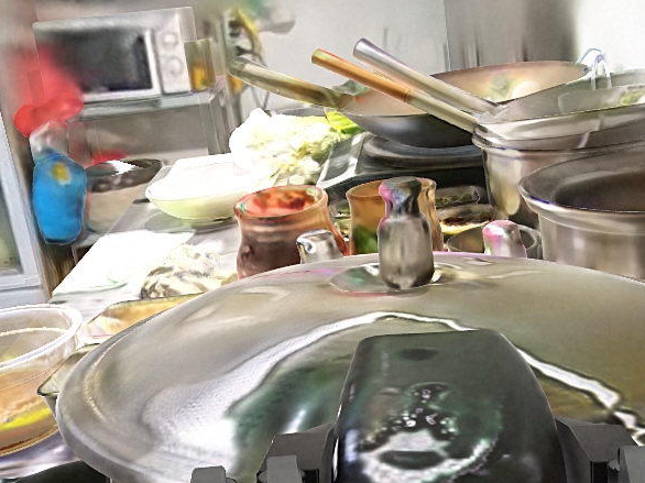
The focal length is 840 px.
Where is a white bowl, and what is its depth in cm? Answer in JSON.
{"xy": [227, 185], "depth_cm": 144.2}
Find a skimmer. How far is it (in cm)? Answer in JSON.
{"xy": [387, 88], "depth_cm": 107.5}
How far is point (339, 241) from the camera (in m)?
0.764
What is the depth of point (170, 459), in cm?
24.7
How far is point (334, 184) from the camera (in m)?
1.181
